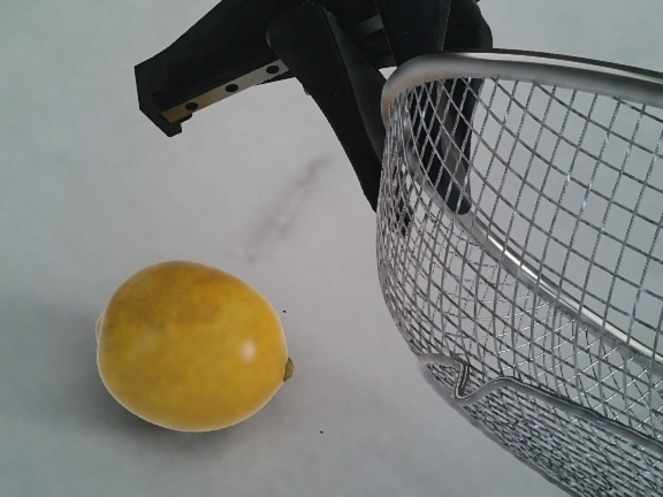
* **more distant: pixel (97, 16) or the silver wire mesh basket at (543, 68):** pixel (97, 16)
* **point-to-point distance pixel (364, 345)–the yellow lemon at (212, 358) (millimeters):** 87
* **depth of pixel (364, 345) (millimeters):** 551
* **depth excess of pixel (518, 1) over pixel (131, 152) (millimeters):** 104
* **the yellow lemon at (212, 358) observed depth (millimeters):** 481
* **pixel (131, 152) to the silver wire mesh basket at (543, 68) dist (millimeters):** 343
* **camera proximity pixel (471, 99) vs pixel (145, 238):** pixel (471, 99)
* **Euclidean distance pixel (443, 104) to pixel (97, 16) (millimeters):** 296
